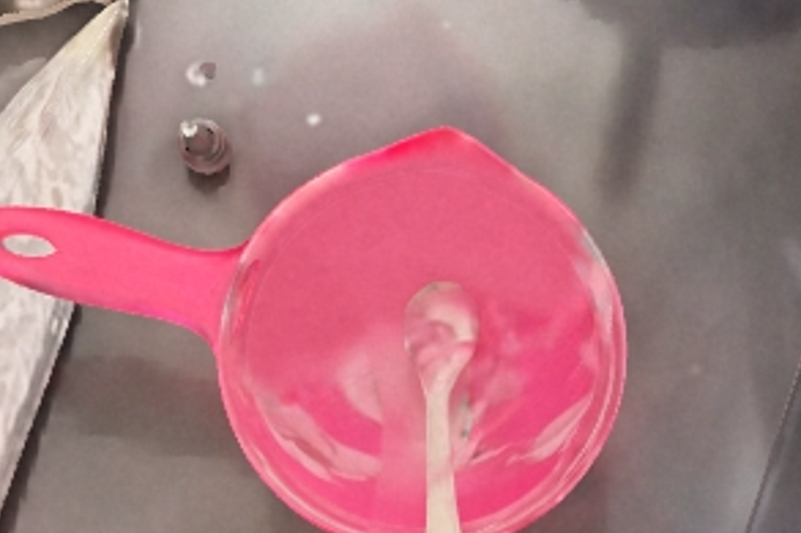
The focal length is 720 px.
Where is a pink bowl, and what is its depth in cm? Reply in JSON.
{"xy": [512, 252], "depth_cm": 35.8}
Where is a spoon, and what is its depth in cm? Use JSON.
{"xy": [427, 334], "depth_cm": 35.5}
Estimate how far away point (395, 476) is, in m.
0.354
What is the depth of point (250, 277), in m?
0.302
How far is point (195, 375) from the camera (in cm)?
37.2
